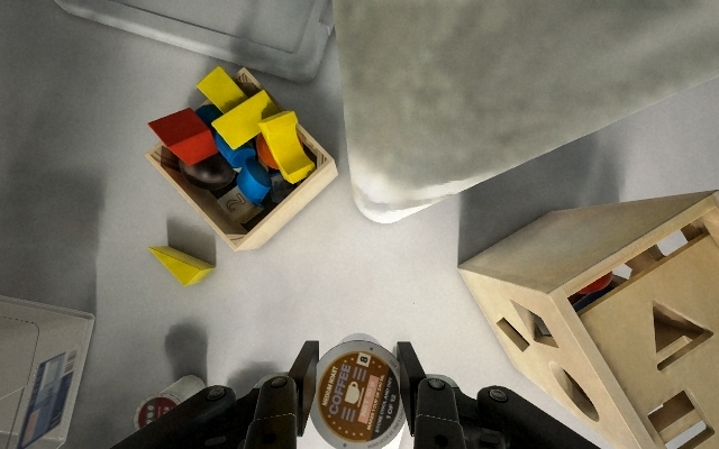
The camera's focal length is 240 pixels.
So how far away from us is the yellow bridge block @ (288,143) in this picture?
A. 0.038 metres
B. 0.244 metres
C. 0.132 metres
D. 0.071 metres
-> B
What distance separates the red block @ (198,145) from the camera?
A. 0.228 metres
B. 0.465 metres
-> A
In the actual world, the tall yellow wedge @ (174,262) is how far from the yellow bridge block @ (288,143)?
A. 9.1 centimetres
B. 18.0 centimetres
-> B
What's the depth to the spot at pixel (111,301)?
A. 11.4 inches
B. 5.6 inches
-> A
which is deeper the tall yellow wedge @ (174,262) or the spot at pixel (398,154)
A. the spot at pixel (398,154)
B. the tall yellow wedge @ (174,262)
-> B
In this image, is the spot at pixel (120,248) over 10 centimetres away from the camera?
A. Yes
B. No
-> A
